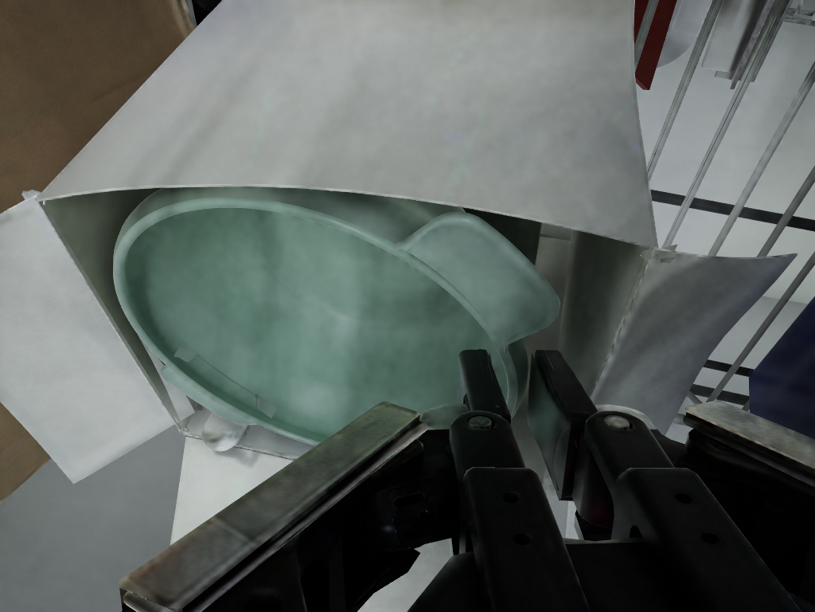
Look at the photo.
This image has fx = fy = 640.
### How far forward of the tool tip is the spot at pixel column 64, row 392, along the tool axis? Roughly is fine.
4cm

### How far forward of the tool tip is the spot at pixel column 550, row 247, along the tool axis? Roughly is fine.
14cm

### How far forward of the tool tip is the spot at pixel column 219, row 73, along the tool axis? Roughly is fine.
4cm

### which direction should the robot hand go, and how much, to face the spot at pixel column 64, row 392 straight on
Roughly is fine.
14cm left; 2cm down

### need to line up on the spot at pixel column 550, row 247, how much each way
Roughly is fine.
4cm right; 0cm up

### Say whether the arm needs to shift left or right to align with the spot at pixel column 219, row 73.
Left

### Tell me whether the spot at pixel column 219, row 73 is above or below the gripper axis in the wrist view, and how far. Roughly is fine.
8cm up

